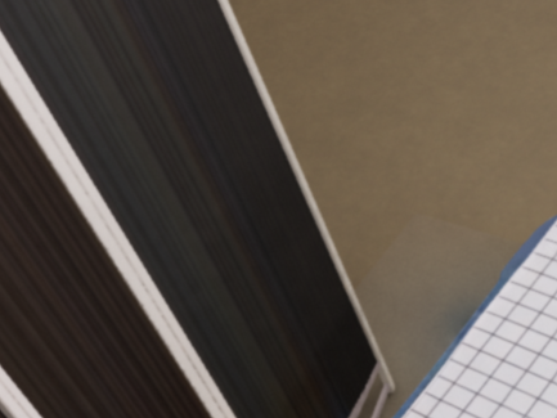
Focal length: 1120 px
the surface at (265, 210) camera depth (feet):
7.3
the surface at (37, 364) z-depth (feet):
4.2
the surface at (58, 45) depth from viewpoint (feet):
5.5
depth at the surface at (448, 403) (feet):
5.9
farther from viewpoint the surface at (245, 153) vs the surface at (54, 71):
surface at (245, 153)
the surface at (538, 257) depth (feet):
6.4
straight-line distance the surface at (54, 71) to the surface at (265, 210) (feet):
2.1
